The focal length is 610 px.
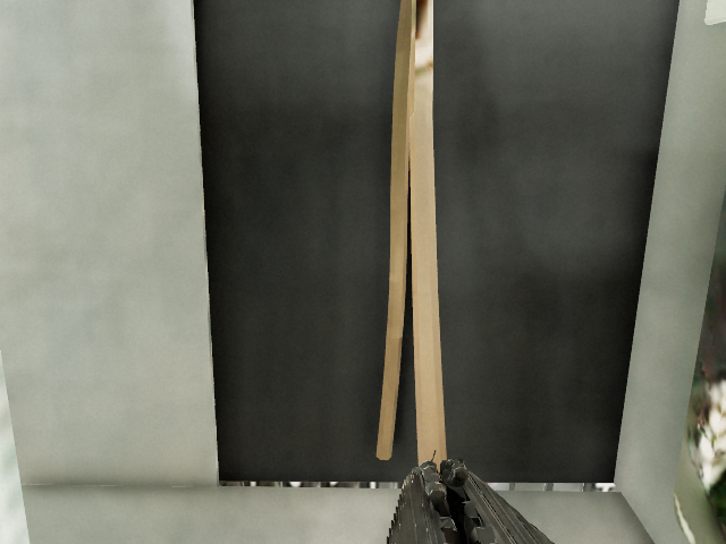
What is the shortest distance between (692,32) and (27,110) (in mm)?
178

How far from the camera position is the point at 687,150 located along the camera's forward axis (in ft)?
0.527

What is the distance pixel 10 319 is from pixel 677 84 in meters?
0.202

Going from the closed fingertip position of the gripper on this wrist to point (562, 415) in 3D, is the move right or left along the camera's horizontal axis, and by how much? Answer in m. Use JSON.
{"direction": "right", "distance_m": 0.053}

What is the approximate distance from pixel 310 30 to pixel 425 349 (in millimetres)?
106

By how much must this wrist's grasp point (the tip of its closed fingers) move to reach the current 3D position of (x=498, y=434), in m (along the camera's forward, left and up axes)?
(0.105, -0.033, -0.017)

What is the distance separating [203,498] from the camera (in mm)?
192

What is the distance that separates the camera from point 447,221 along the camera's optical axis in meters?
0.183

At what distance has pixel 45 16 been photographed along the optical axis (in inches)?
6.33

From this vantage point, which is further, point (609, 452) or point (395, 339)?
point (609, 452)

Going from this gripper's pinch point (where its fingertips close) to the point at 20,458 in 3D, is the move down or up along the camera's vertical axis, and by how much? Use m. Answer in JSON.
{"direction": "down", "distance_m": 0.024}

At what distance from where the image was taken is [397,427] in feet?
0.653

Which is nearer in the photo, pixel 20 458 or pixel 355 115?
pixel 355 115

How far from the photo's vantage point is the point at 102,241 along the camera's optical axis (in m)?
0.176

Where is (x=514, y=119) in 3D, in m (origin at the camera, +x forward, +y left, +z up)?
(0.175, -0.043, 0.043)

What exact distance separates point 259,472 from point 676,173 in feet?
0.508

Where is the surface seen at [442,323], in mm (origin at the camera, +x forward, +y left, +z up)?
(191, -25, -16)

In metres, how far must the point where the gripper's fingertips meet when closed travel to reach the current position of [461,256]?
0.101

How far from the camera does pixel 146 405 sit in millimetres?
190

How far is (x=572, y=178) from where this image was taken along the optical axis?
0.587 feet

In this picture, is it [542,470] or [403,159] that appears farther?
[542,470]

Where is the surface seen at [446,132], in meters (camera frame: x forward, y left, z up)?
(0.176, -0.024, 0.040)

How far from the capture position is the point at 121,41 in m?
0.162

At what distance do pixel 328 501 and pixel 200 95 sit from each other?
0.128 meters

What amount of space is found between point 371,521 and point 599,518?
0.069m
